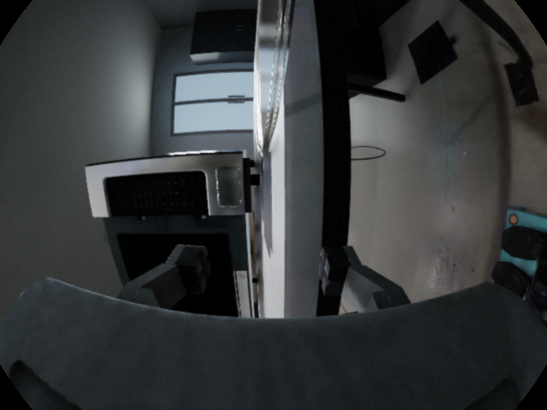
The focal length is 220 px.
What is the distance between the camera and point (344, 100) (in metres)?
0.164

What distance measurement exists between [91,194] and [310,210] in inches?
15.63

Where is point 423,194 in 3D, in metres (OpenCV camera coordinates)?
(0.690, -0.049, 0.839)

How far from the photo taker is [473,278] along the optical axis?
0.529 meters

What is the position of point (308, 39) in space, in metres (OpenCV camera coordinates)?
(0.024, -0.111, 0.115)

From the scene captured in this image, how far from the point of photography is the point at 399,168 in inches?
39.83

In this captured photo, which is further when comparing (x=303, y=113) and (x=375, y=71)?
(x=375, y=71)

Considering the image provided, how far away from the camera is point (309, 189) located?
0.131 meters

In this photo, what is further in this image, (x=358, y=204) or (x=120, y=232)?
(x=358, y=204)

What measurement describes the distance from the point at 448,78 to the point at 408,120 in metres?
0.328

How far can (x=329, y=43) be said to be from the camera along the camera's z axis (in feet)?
0.505

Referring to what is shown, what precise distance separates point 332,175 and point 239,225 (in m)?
0.244

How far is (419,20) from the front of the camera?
0.599 metres

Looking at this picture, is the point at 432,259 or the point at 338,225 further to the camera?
the point at 432,259

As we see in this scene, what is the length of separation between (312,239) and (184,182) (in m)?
0.260

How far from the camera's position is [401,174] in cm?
100.1

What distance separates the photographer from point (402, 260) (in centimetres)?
98.5

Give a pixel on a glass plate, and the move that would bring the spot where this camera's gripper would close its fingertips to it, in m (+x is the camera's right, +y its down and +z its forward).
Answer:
(276, 48), offset (0.006, -0.095, -0.026)
